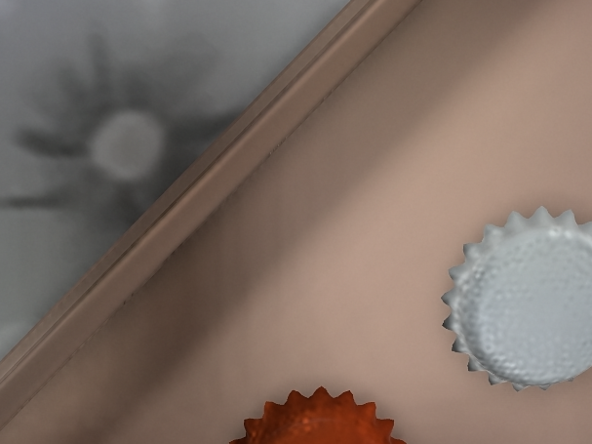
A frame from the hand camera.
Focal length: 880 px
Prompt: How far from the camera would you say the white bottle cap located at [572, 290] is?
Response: The estimated depth of the white bottle cap located at [572, 290] from the camera is 0.141 meters.

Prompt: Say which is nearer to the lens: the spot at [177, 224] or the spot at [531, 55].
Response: In the comparison between the spot at [177, 224] and the spot at [531, 55], the closer to the camera is the spot at [177, 224].

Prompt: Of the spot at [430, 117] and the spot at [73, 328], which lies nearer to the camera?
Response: Between the spot at [430, 117] and the spot at [73, 328], the one more in the foreground is the spot at [73, 328].

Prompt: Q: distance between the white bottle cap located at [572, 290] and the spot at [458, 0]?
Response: The white bottle cap located at [572, 290] and the spot at [458, 0] are 0.049 meters apart.

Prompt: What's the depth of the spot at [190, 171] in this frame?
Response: From the viewpoint of this photo, the spot at [190, 171] is 0.097 meters away.

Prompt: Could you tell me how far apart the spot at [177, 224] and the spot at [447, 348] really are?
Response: The distance from the spot at [177, 224] to the spot at [447, 348] is 0.056 meters.

